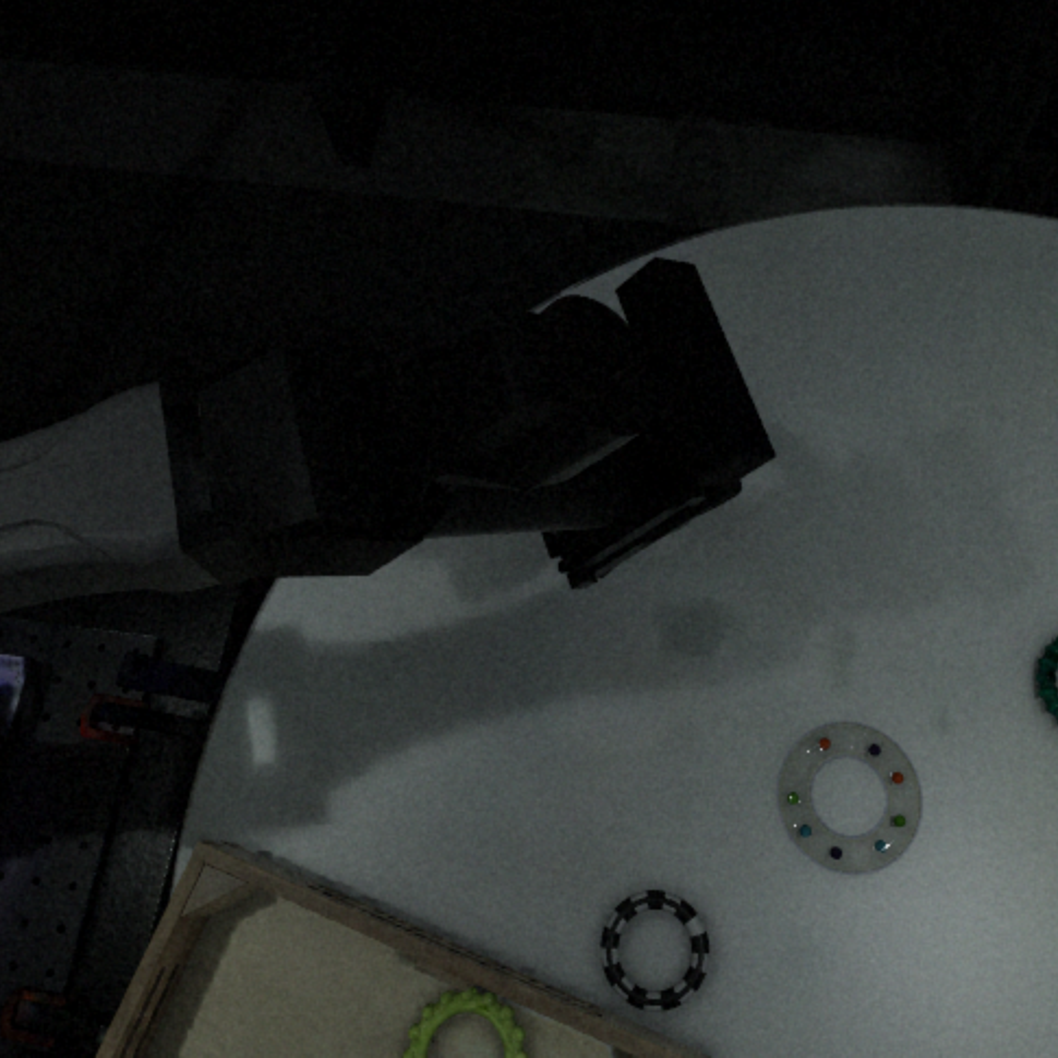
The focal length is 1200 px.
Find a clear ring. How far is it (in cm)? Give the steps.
Location: (869, 744)
Opposite edges: (849, 722), (849, 874)
Span in the image = 874 - 722 = 152 px
Actual span ≈ 8.2 cm
Depth = focal length · actual span / span in the image = 1200 · 8.2 / 152 = 64.7 cm
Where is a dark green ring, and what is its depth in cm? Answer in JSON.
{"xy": [1043, 679], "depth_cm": 71.1}
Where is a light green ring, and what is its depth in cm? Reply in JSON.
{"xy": [430, 1019], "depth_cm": 65.1}
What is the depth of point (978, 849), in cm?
68.6
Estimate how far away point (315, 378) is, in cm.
42.3
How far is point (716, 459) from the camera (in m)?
0.454
